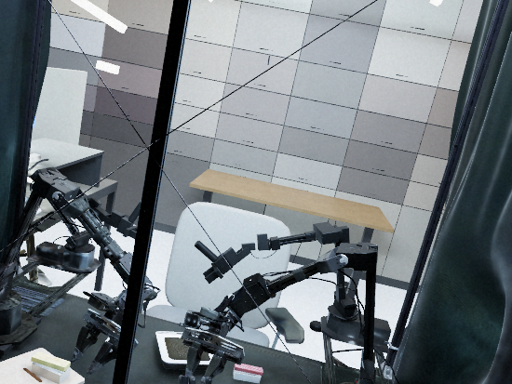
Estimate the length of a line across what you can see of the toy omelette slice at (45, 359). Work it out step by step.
Real size ≈ 7.8 cm
Edge pixels: (32, 355), (68, 367)
Size in pixels = sqrt((68 - 32)^2 + (367 - 355)^2) = 38 px
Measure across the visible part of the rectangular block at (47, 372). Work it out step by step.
Real size ≈ 7.9 cm
Edge pixels: (30, 370), (69, 376)
Size in pixels = sqrt((69 - 30)^2 + (376 - 370)^2) = 39 px
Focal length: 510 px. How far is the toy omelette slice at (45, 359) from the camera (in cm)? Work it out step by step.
Distance = focal length * real size / size in pixels = 510 * 7.8 / 38 = 104.7 cm
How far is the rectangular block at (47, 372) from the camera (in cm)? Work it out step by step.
Distance = focal length * real size / size in pixels = 510 * 7.9 / 39 = 103.3 cm
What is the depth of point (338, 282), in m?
1.657
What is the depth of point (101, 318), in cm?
118.2
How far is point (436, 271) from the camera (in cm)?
130.4
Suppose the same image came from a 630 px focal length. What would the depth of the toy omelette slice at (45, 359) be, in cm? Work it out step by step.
Distance = focal length * real size / size in pixels = 630 * 7.8 / 38 = 129.3 cm
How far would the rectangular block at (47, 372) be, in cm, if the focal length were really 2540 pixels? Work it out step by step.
Distance = focal length * real size / size in pixels = 2540 * 7.9 / 39 = 514.5 cm
